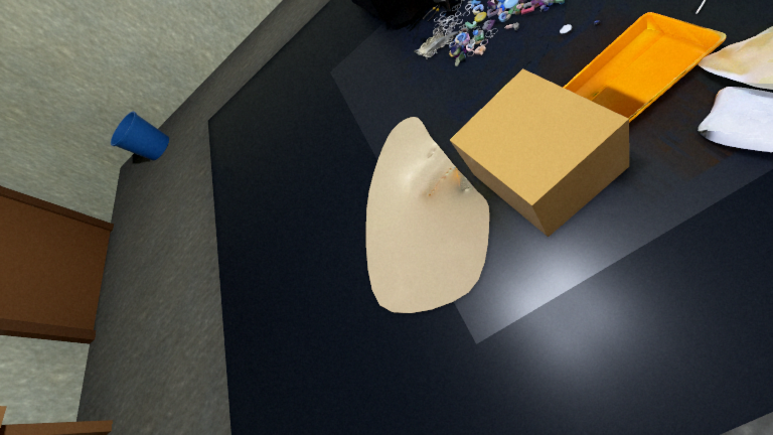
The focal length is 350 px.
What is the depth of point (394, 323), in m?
1.09
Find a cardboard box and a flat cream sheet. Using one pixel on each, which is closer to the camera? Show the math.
Cardboard box: at (556, 150), depth ≈ 81.5 cm
Flat cream sheet: at (433, 207), depth ≈ 117.4 cm
Compare the depths: 81.5 < 117.4
Closer: cardboard box
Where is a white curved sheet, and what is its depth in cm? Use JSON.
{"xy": [726, 123], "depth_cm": 80.3}
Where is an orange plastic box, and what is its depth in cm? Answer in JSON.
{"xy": [629, 73], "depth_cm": 100.5}
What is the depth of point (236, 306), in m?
1.53
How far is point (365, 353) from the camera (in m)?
1.10
